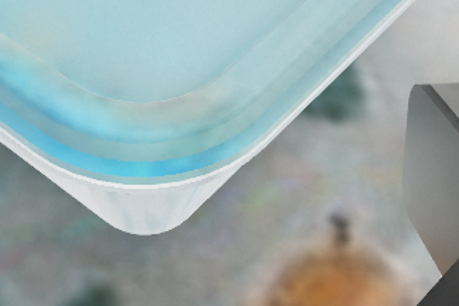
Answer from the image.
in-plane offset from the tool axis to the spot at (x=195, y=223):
1 centimetre to the right, then 2 centimetres down.
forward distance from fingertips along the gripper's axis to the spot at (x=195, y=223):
1 centimetre.
